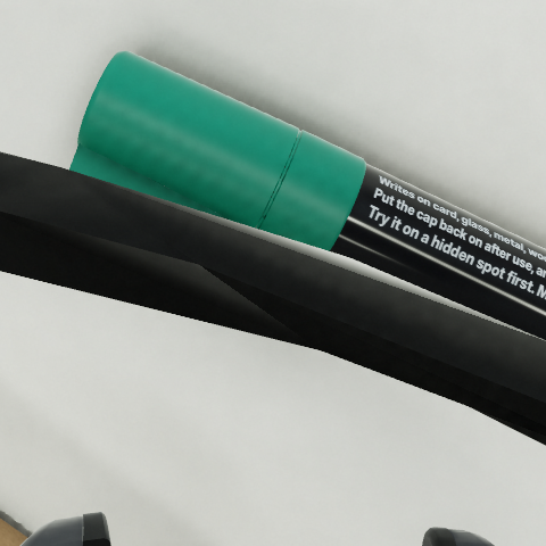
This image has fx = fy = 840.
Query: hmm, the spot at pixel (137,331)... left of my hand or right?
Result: left
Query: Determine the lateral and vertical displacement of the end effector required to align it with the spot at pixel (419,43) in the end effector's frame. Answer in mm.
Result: right 16 mm; up 51 mm
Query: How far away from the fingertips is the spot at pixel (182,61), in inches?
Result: 3.0 in
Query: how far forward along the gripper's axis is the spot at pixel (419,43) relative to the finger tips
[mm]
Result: 52 mm
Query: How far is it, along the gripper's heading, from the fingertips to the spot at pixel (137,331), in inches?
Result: 2.1 in
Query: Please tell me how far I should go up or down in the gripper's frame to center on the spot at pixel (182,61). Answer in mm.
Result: up 48 mm
